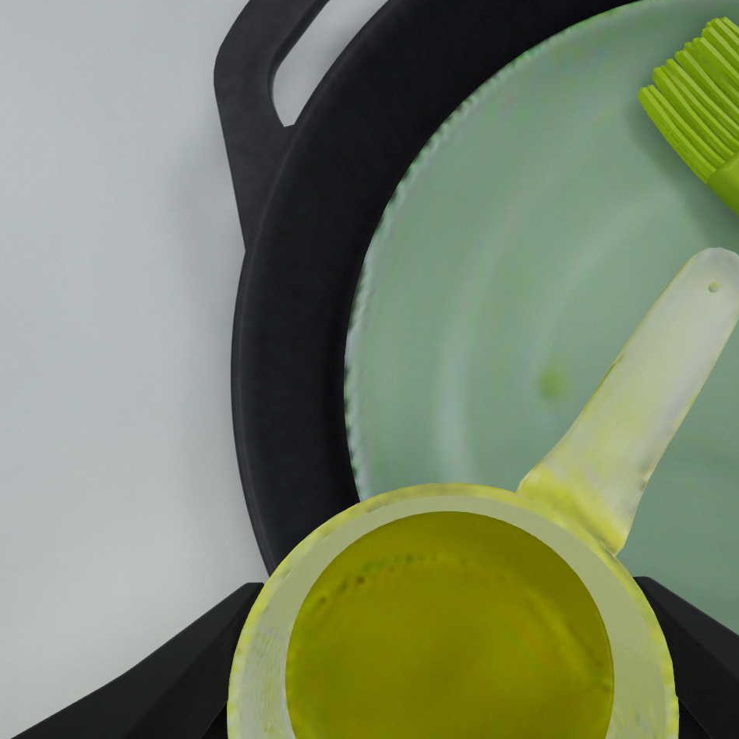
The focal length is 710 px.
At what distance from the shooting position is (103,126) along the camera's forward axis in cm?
19.3

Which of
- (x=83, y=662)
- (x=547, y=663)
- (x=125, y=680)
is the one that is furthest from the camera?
(x=83, y=662)

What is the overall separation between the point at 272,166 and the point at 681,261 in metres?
0.10

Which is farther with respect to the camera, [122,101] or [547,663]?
[122,101]

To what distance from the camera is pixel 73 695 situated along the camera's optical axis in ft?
0.57

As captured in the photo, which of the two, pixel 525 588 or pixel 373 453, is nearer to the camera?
pixel 525 588

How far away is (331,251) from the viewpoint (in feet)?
0.55

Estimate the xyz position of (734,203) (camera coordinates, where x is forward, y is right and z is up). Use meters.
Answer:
(0.159, 0.083, 0.038)

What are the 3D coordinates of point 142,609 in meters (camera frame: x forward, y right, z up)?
(0.176, -0.056, -0.059)

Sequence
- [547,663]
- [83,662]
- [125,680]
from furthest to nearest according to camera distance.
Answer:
[83,662], [547,663], [125,680]

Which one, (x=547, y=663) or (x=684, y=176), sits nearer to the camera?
(x=547, y=663)

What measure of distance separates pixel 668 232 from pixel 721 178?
1.6cm

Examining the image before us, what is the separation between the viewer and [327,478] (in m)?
0.16

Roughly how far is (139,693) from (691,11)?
0.17 m

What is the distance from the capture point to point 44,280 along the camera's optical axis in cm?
18.9

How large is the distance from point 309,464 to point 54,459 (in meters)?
0.07

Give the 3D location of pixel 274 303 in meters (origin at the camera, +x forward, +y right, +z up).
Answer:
(0.154, -0.020, 0.014)

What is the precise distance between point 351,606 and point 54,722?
0.05 meters

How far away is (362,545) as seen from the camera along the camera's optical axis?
0.11 m

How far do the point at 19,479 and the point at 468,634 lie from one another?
13.0 cm

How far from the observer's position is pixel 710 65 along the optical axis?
0.16 m

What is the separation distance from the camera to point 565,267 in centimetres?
16.8

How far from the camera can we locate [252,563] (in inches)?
6.88
